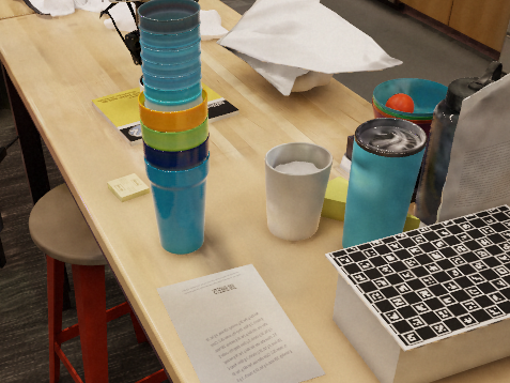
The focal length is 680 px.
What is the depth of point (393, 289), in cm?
74.3
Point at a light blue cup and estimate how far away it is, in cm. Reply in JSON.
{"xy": [166, 14], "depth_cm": 82.0}
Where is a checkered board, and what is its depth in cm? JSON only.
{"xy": [408, 293], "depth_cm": 73.6}
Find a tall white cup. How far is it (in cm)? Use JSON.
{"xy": [283, 209], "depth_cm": 94.1}
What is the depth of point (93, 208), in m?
1.070
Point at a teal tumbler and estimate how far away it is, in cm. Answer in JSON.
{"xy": [400, 154], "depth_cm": 81.8}
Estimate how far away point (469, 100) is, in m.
0.771
